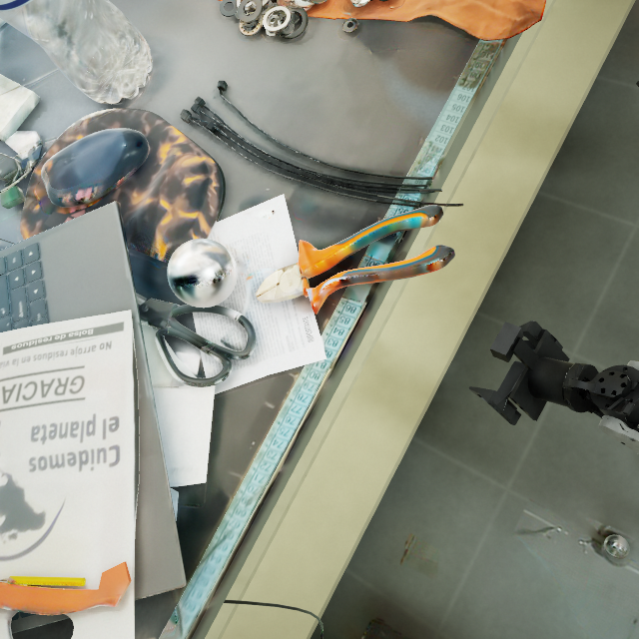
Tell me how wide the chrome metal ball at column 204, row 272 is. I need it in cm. Approx. 5.5 cm
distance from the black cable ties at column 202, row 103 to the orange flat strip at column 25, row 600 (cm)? Approx. 44.5 cm
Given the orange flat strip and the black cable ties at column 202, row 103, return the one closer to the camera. The orange flat strip
